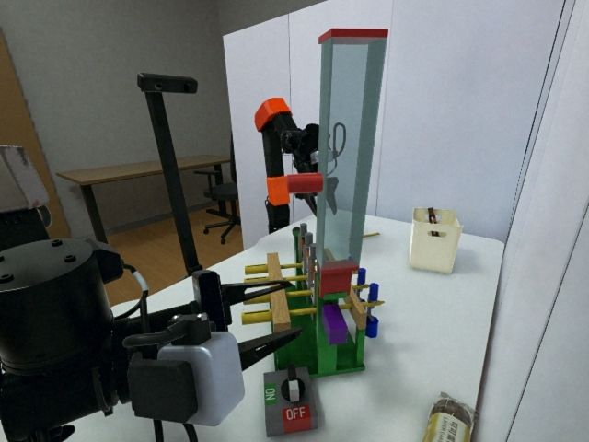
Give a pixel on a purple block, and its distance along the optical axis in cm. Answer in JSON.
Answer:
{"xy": [331, 330], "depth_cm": 29.4}

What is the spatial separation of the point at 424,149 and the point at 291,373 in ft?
2.573

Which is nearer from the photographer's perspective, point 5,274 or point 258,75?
point 5,274

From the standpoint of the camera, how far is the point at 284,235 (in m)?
0.865

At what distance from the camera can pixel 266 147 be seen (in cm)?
89.8

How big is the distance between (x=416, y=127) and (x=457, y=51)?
0.698 ft

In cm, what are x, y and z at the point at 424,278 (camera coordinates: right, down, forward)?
(29.4, 13.0, 60.8)

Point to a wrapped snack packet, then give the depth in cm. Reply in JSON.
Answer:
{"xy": [443, 425], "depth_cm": 28.5}

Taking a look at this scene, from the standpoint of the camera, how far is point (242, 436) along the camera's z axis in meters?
0.311

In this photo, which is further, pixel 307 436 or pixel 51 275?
pixel 307 436

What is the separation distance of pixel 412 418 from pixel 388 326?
15.7cm

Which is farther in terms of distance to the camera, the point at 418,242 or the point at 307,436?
the point at 418,242

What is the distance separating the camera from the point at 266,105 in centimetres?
80.3

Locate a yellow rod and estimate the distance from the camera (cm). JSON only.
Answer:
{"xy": [265, 314], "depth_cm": 37.1}

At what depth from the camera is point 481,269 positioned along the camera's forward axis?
63.8cm

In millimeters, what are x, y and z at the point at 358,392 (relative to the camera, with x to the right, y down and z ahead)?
(85, 228, 357)

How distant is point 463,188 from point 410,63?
407 mm

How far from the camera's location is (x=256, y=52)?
1162mm

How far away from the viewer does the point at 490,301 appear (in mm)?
526

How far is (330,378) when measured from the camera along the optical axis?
1.239 ft

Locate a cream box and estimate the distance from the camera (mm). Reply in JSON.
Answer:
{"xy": [429, 257], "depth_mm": 622}
